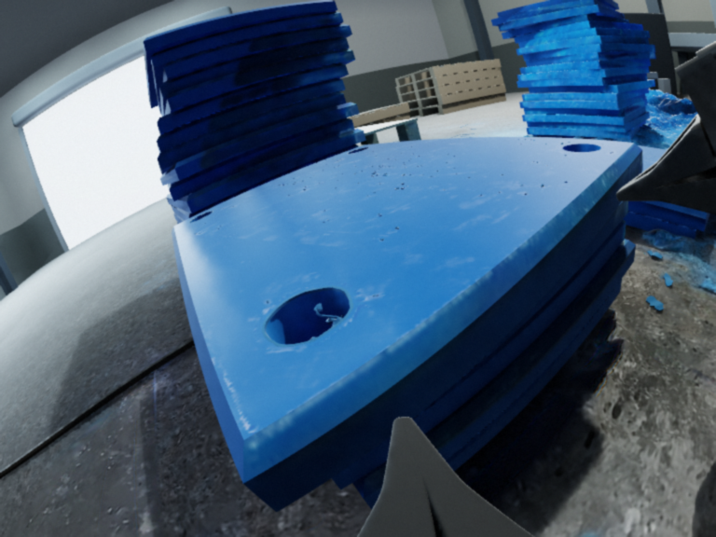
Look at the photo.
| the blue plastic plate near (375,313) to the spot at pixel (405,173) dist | 0.217 m. |
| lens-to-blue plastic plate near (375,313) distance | 0.125 m. |
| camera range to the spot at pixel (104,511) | 0.276 m. |
